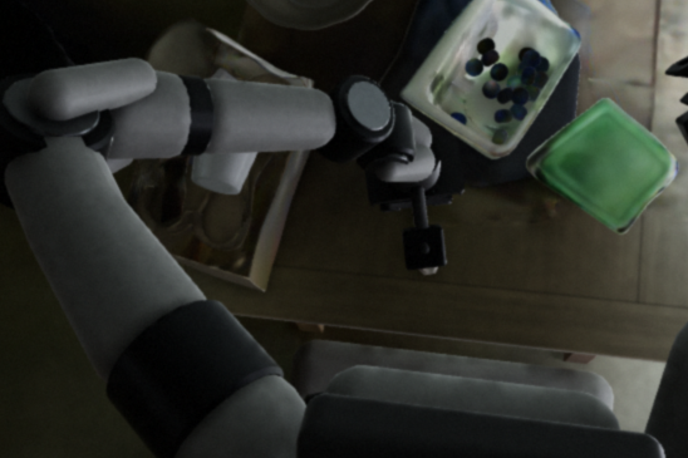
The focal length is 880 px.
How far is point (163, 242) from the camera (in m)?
1.125
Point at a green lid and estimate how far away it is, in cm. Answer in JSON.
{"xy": [589, 162], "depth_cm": 102.3}
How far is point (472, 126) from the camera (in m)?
1.121
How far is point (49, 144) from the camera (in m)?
0.576
